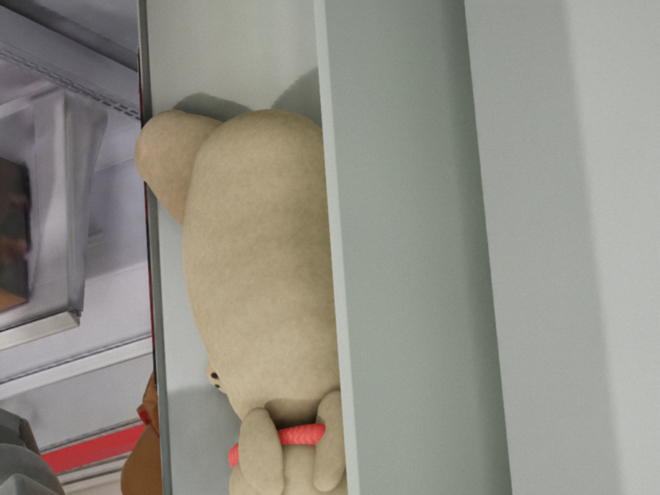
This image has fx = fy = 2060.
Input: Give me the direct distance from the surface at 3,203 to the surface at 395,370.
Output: 1.37 m
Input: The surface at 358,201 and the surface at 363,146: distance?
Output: 0.06 m
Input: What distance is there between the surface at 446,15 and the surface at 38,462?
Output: 0.58 m
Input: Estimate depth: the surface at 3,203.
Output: 2.94 m
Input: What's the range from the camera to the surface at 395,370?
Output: 1.68 m
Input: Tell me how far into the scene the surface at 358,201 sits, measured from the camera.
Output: 1.70 m
